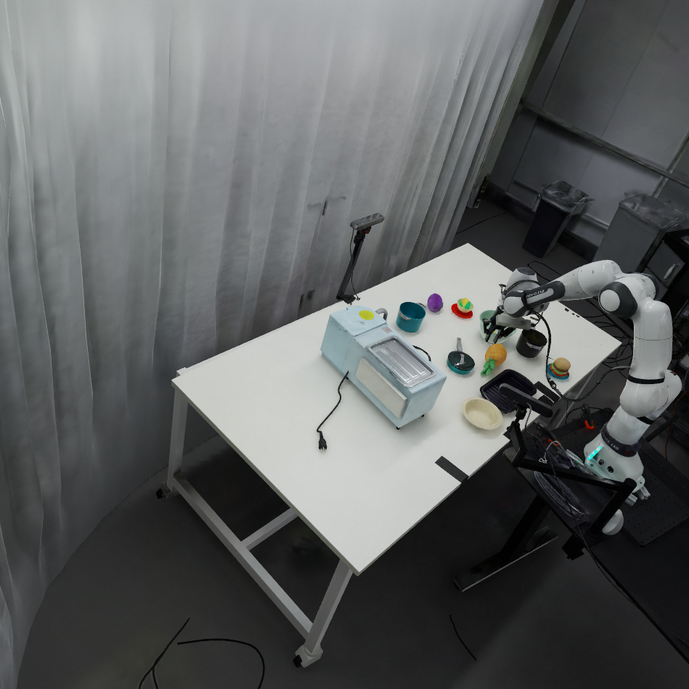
How far into the scene is point <546, 459>, counting from the camera?
Options: 1.14 m | 2.29 m
2.29 m

What distance separates the blue cooking pot @ <414, 311> from the camera?
Options: 9.32 m | 6.22 m | 4.16 m | 2.77 m
2.77 m

Estimate depth: the light blue toaster oven @ <348, 322>.
Options: 1.13 m | 2.34 m
2.34 m

In this picture, how far from the camera is the metal tray @ <406, 360>?
Options: 2.28 m | 1.23 m | 4.22 m
2.28 m

How far off is point <328, 433> from whoever took this picture?
Options: 3.86 m | 6.76 m | 11.82 m | 2.21 m
2.21 m

Is the separation between point <491, 482> and the camera under 2 m?
Options: Yes | No
No

Distance from the blue cooking pot @ <414, 311> to the light blue toaster oven @ <348, 322>?
Options: 0.81 m | 0.52 m
0.52 m

